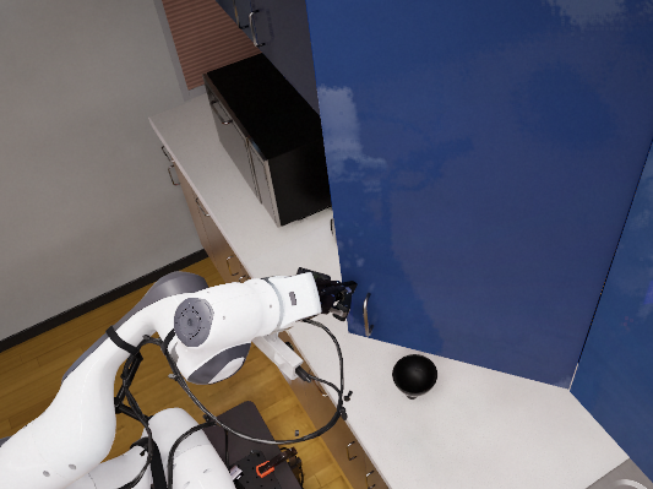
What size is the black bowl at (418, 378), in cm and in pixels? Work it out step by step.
Physical size ~ 12.4 cm
Opposite edges: (399, 359), (430, 390)
Apparent size = sqrt((430 - 399)**2 + (390 - 359)**2) = 44 px
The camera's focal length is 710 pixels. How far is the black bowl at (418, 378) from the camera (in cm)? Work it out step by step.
Depth = focal length * physical size / apparent size = 710 * 12.4 / 44 = 200.1 cm
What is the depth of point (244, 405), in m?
1.890
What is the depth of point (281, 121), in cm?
220.3
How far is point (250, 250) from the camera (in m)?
2.296
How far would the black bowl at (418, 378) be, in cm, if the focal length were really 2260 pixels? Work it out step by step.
Depth = focal length * physical size / apparent size = 2260 * 12.4 / 44 = 636.9 cm
